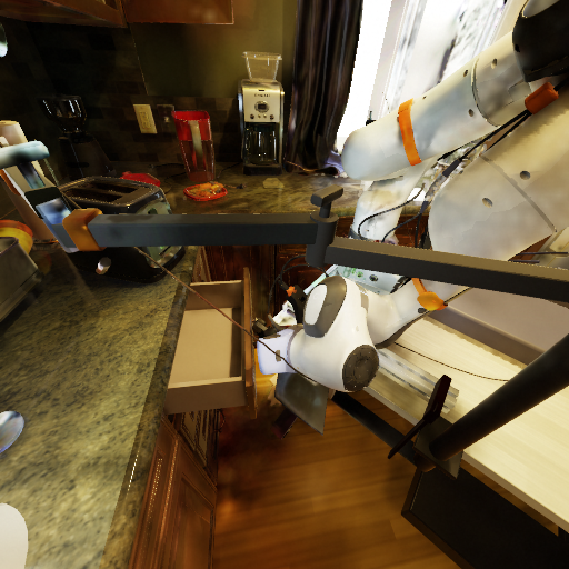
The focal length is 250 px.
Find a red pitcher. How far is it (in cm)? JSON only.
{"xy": [189, 122], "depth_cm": 92.9}
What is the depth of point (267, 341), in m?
0.437
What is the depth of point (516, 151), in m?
0.226
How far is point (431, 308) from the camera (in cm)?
37.4
